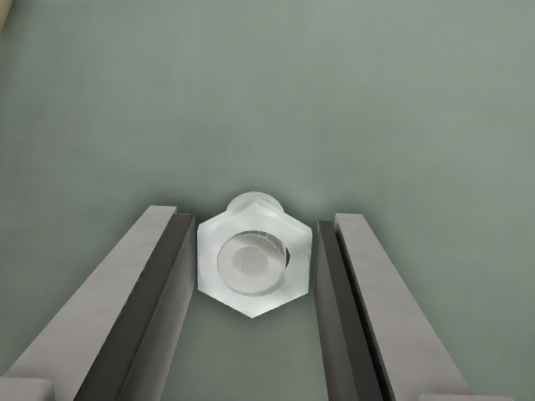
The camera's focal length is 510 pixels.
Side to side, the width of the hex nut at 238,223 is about 1.7 cm.
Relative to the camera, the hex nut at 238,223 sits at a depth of 7.5 cm.
